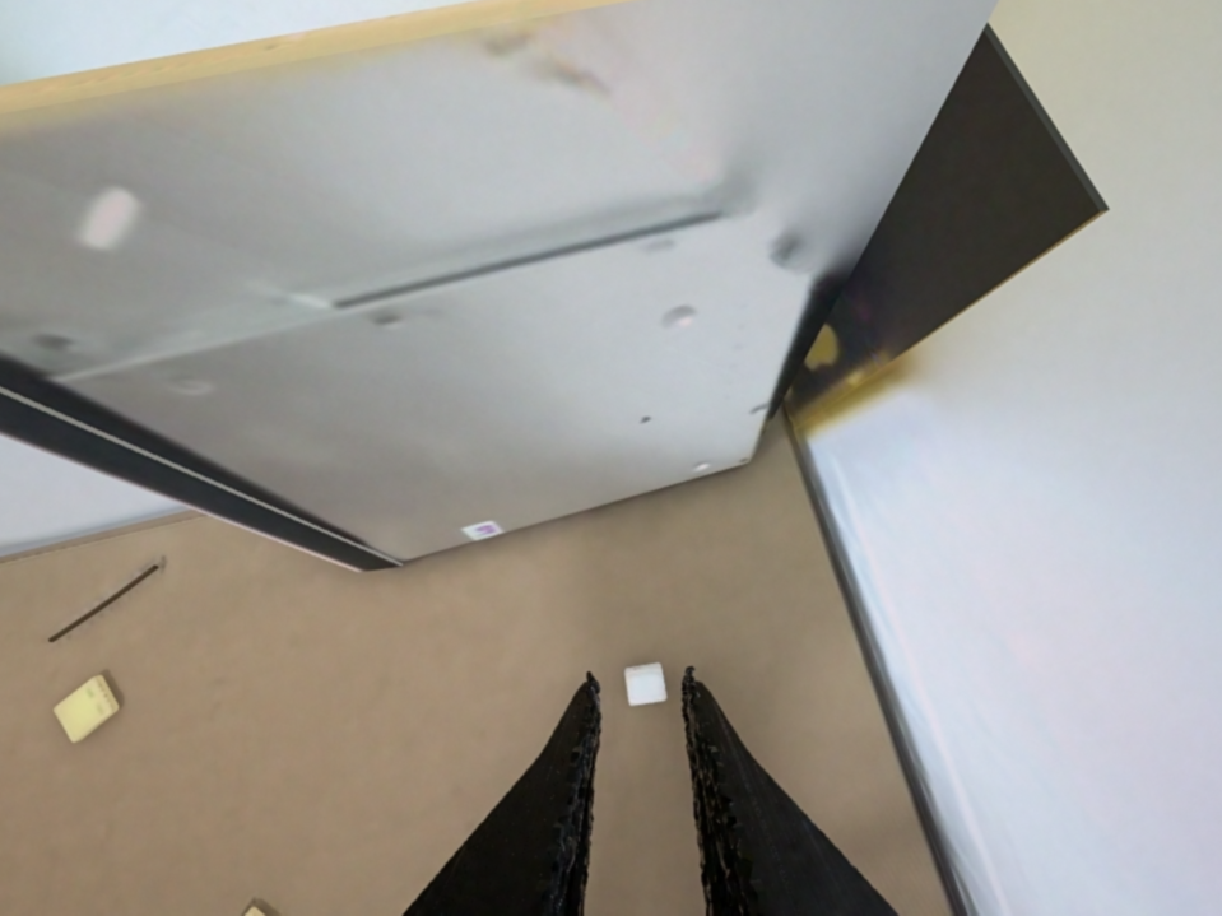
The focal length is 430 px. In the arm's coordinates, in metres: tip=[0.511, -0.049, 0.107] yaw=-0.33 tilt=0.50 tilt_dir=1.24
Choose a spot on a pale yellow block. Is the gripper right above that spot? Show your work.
Pale yellow block: at (92, 710)
Going straight down, the gripper lands at: (641, 671)
Error right in the picture ≈ -0.179 m
Error up in the picture ≈ -0.012 m
Picture right, in the arm's axes = (cos(yaw), sin(yaw)) = (cos(-0.33), sin(-0.33)) = (0.946, -0.324)
Picture up, in the arm's axes = (-sin(yaw), cos(yaw)) = (0.324, 0.946)
Move = error right × picture right + error up × picture up = -0.179 × (0.946, -0.324) + (-0.012) × (0.324, 0.946) = (-0.173, 0.047) m
Goal = tip + move = (0.511, -0.049) + (-0.173, 0.047) = (0.338, -0.002) m
Distance to move = √((-0.173)² + 0.047²) = 0.179 m
Lined up (within 0.02 m)? 0.179 ≥ 0.02, so no
